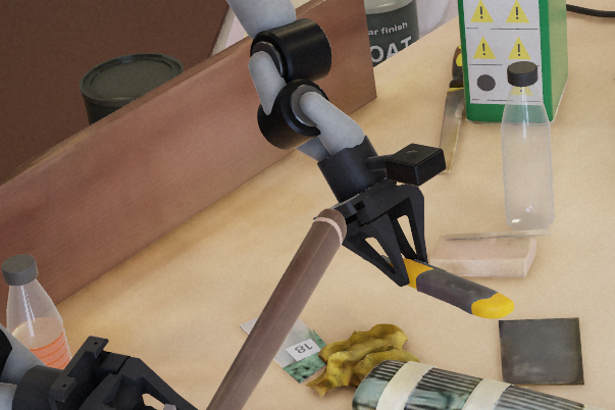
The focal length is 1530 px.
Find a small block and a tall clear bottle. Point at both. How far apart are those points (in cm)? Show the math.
Small block: at (467, 257), depth ≈ 167.3 cm
Tall clear bottle: at (524, 108), depth ≈ 165.4 cm
Offset across the image ≈ 17.2 cm
Depth offset = 167.3 - 165.4 = 1.9 cm
Straight-line distance = √(offset across the image² + depth offset²) = √(17.2² + 1.9²) = 17.3 cm
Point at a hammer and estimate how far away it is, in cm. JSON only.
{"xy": [251, 361], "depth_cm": 110.4}
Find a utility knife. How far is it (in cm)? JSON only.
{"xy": [484, 302], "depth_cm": 143.9}
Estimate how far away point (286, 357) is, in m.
1.597
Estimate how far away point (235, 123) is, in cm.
187.5
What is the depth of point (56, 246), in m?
1.715
